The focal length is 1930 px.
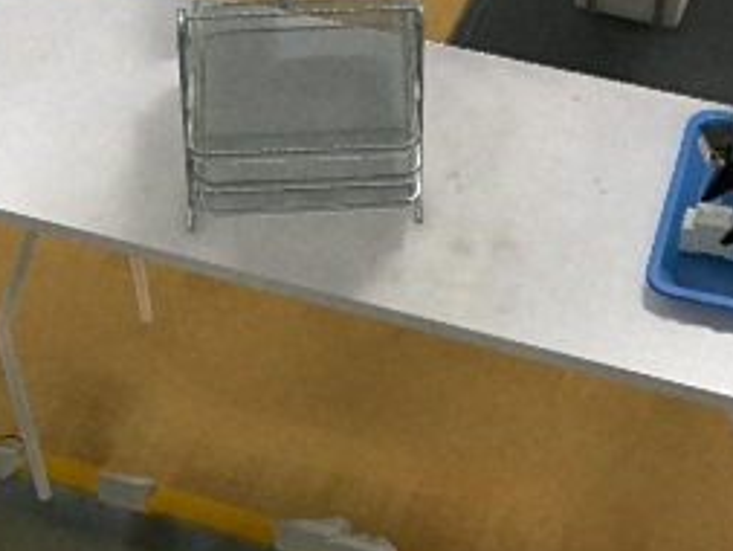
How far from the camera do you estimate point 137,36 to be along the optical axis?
250.0cm

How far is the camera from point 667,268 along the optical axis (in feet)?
7.223

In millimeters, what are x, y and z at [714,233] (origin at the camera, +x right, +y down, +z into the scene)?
(394, -48, 2197)

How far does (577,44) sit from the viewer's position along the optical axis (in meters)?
3.078

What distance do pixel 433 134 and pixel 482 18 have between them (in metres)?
0.801

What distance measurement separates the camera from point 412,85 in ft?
7.154

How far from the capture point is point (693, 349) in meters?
2.143

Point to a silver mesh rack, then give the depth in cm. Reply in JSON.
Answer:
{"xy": [299, 44], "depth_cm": 227.2}

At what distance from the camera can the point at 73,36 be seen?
2.503 m

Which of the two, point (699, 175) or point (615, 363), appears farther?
point (699, 175)

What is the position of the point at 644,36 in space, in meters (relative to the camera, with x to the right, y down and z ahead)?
(0.445, -0.382, 3.086)

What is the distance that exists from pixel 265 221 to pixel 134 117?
24.7cm

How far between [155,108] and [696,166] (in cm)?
67.2

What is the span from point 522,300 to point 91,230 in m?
0.517

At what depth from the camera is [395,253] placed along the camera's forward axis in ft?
7.367

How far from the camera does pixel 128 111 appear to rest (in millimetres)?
2410

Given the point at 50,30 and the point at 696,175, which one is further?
the point at 50,30
